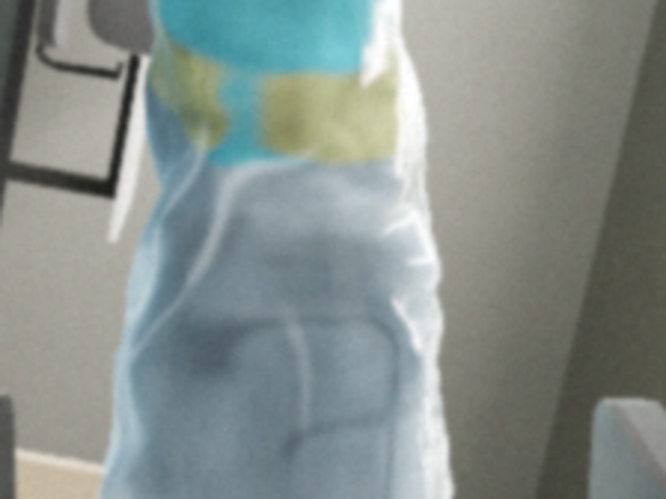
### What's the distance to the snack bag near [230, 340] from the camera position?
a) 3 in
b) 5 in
b) 5 in

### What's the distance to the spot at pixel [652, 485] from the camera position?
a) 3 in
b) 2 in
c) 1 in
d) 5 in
d) 5 in

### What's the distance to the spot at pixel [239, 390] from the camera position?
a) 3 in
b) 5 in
b) 5 in

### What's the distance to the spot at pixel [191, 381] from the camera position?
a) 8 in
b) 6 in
b) 6 in

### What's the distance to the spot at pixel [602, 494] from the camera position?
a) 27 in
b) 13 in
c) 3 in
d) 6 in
d) 6 in

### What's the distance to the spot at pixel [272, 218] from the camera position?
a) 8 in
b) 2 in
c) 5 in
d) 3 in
c) 5 in

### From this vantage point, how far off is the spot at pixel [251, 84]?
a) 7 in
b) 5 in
b) 5 in

